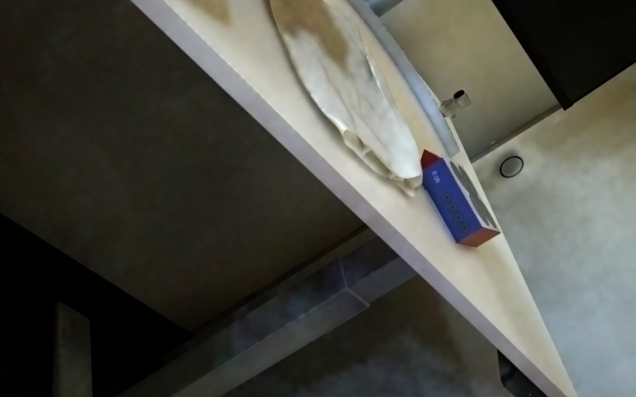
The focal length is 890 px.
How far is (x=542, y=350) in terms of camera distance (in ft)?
4.085

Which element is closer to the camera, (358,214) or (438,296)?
(358,214)

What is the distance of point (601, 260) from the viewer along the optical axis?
161.0 cm

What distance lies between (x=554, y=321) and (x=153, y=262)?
34.28 inches

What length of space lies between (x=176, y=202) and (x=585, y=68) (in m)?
0.859

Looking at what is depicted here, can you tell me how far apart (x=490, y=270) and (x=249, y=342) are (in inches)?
19.92

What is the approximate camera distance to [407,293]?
1837mm

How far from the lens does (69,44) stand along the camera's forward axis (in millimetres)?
1564

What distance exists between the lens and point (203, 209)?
1.885m

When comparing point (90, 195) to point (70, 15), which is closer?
point (70, 15)

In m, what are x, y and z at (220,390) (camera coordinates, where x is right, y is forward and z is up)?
(-0.177, 1.624, -0.350)

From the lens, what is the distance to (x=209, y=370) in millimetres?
1580

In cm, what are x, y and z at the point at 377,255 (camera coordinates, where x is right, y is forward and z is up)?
(10.0, 149.2, -9.6)

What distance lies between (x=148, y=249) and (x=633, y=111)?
1044 millimetres

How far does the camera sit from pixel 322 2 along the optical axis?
1122 mm

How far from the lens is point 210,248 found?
1.969 m

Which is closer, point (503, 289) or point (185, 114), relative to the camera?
point (503, 289)
